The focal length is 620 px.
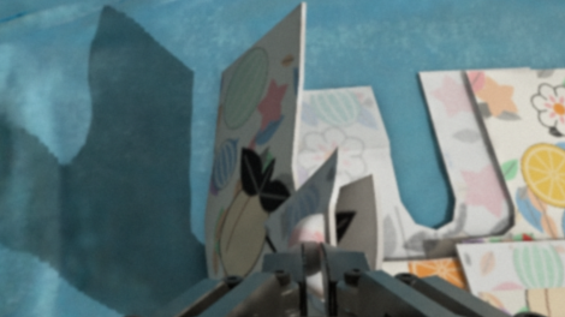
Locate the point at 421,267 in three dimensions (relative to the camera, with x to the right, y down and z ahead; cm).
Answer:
(8.7, 6.9, 40.7)

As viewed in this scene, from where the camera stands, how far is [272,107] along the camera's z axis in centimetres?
35.6

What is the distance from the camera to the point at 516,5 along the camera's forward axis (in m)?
0.524

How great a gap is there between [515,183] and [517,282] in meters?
0.076

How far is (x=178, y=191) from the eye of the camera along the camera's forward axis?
407 millimetres

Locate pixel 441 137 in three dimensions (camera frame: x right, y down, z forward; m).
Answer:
(0.115, -0.016, 0.462)

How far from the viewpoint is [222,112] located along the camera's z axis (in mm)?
410

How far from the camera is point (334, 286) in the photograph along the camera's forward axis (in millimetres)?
177

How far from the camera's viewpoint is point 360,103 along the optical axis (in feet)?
1.489

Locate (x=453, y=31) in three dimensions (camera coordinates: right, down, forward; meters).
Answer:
(0.136, -0.102, 0.506)

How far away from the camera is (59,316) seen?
356mm

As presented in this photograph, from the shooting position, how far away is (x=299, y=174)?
42.2 cm

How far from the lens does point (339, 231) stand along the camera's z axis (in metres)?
0.274

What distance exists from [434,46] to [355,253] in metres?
0.335
